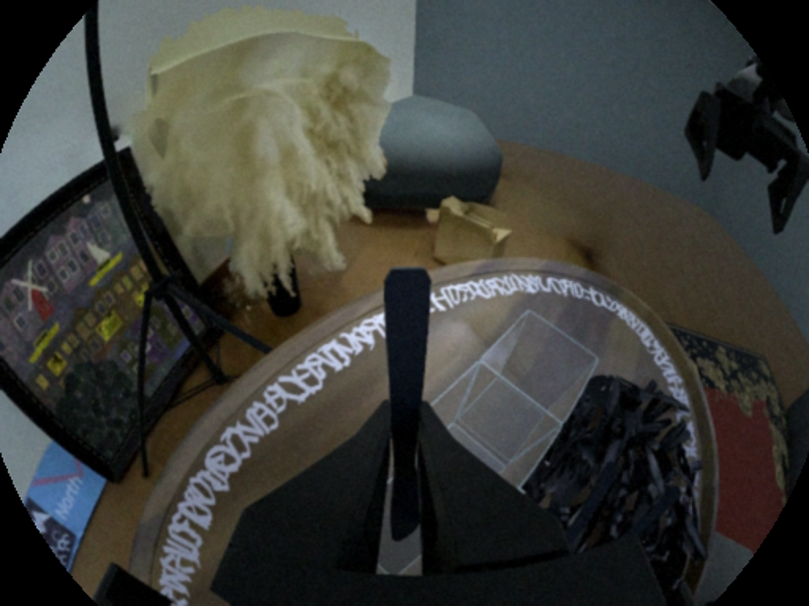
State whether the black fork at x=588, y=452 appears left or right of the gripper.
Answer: right
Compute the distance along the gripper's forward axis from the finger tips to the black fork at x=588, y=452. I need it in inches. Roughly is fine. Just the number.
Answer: 3
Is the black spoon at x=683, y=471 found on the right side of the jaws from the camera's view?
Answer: Yes.
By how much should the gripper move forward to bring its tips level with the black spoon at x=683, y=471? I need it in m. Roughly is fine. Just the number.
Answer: 0.03
